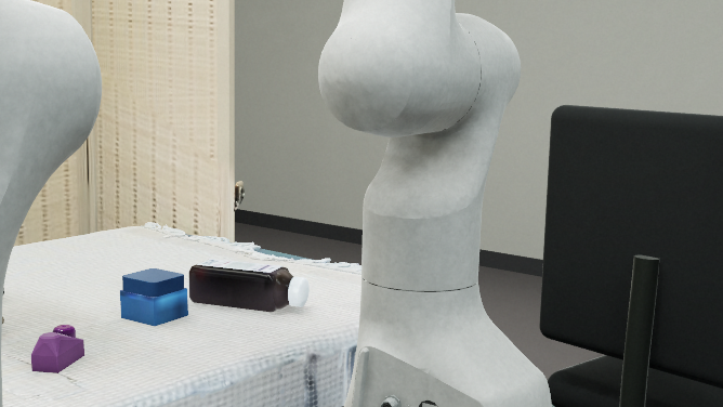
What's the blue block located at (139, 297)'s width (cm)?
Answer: About 9cm.
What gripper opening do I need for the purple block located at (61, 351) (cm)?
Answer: About 6cm.
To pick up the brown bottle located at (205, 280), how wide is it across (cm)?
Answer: About 7cm.
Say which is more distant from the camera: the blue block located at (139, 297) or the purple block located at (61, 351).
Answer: The blue block.
